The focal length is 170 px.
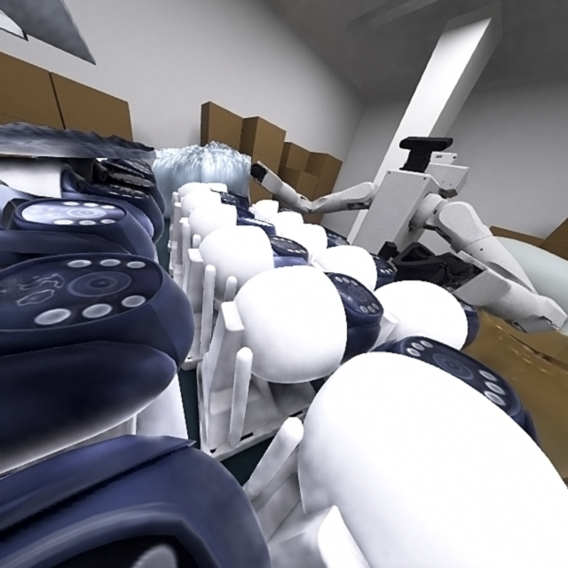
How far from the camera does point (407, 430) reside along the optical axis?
71 millimetres

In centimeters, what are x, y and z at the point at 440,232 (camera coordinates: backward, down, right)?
(-78.5, -22.9, 70.3)

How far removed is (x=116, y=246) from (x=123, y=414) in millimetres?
135

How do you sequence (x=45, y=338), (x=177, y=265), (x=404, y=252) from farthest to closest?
(x=404, y=252) > (x=177, y=265) > (x=45, y=338)

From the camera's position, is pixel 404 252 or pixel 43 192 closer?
pixel 43 192

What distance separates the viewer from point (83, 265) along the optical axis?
10.0 centimetres

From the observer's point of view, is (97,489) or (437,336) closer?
(97,489)

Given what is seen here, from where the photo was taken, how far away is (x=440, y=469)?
0.204ft

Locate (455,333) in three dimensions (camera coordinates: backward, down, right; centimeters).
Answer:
(-19.9, 5.6, 19.5)

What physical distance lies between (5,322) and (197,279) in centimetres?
14.6

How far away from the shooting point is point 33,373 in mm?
61

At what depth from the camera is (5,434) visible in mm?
60

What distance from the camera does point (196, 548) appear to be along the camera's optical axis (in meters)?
0.036

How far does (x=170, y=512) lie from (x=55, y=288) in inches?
4.20

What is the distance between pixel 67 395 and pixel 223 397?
119 mm

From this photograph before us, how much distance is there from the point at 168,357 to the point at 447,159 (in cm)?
124.7

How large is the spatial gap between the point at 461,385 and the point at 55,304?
194 millimetres

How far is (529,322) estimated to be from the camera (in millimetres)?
537

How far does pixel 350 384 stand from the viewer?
0.100 m

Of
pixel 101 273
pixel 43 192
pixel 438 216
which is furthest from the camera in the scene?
pixel 438 216

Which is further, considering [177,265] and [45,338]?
[177,265]

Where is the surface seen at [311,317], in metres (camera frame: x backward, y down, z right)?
(-0.130, 0.025, 0.021)

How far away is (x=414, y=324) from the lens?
199 millimetres
